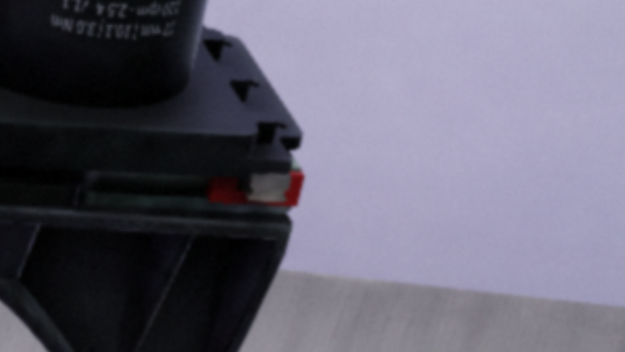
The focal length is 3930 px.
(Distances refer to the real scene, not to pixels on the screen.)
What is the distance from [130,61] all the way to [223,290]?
0.077 meters

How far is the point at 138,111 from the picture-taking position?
0.831 meters

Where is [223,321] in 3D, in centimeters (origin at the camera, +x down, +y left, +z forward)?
(3.3, 2.0, 88.0)

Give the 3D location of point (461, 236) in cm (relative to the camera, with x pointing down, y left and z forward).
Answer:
(2.0, -4.9, 130.3)

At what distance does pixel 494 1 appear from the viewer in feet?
4.122

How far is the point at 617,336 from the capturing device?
1231 millimetres

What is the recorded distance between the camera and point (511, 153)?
4.210ft

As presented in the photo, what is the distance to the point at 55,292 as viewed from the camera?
0.868 m

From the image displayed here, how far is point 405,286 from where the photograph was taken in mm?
1256

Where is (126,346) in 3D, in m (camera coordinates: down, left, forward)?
(0.038, 0.042, 0.881)

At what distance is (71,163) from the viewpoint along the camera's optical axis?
0.822m

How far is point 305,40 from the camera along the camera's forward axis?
1.277m

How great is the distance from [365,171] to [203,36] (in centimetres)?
42.7

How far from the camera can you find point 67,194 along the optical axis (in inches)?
32.79
